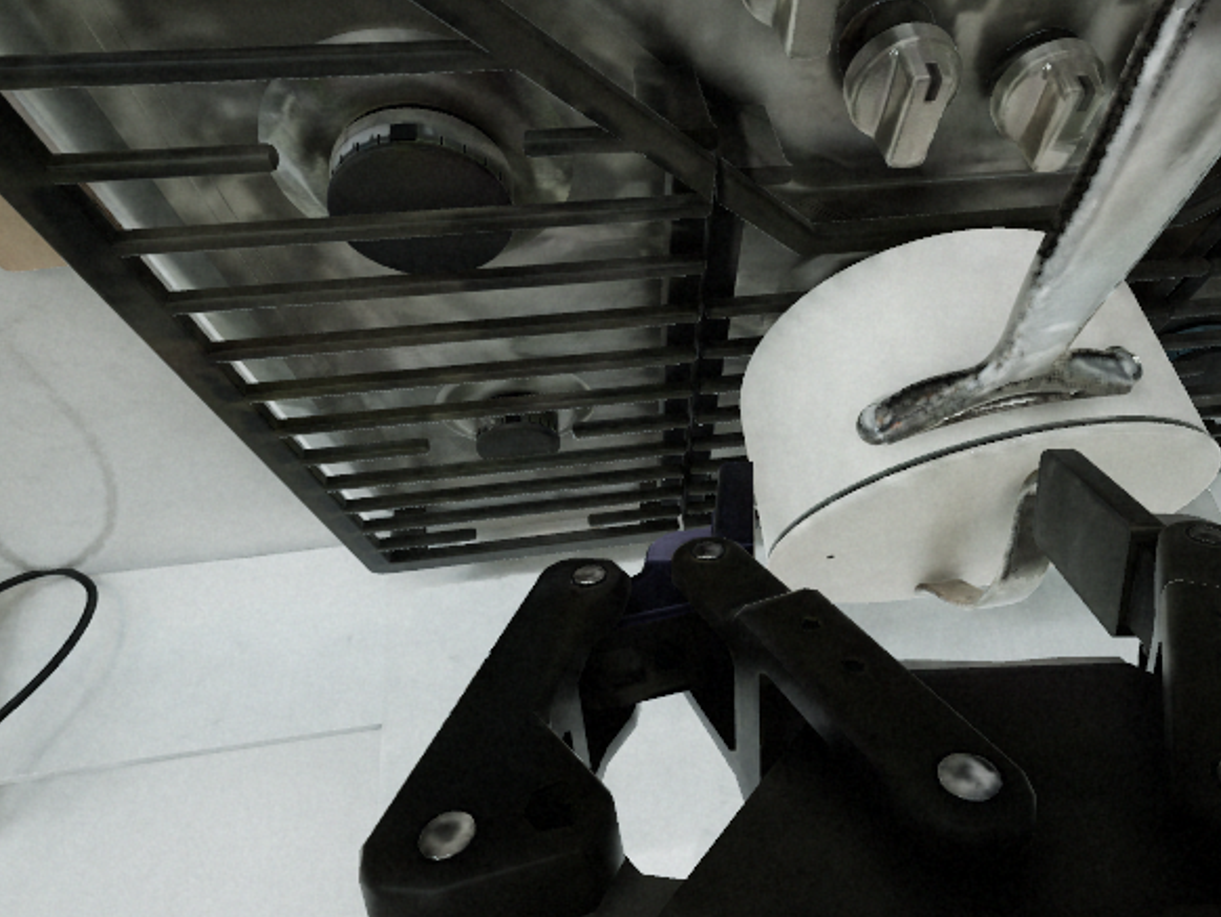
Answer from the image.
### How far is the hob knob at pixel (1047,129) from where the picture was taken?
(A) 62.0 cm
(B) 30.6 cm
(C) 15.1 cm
(B)

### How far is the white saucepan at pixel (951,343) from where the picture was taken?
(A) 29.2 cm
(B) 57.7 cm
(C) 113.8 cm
(A)

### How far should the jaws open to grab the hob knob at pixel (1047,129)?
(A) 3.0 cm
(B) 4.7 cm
(B)

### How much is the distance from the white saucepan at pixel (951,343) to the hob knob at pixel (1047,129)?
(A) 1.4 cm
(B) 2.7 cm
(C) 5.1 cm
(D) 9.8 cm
(D)

